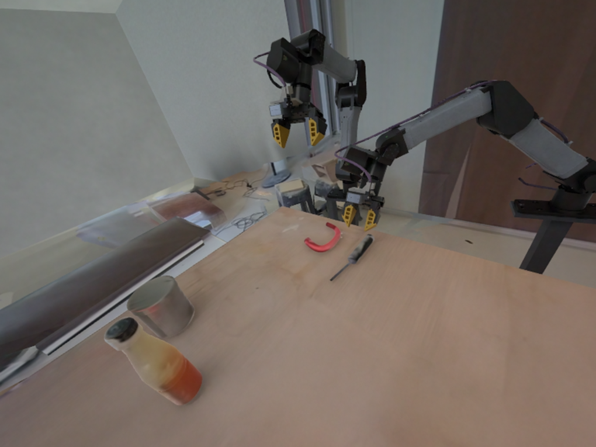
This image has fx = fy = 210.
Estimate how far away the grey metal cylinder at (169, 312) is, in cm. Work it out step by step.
Real size ≈ 14.5 cm
Edge pixels: (142, 285), (185, 328)
Size in pixels = sqrt((185 - 142)^2 + (328 - 285)^2) = 61 px
Distance from the camera = focal length * real size / size in pixels = 210 * 14.5 / 61 = 49.9 cm
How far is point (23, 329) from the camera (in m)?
0.597
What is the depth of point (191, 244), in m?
0.842
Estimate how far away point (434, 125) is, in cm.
50.8
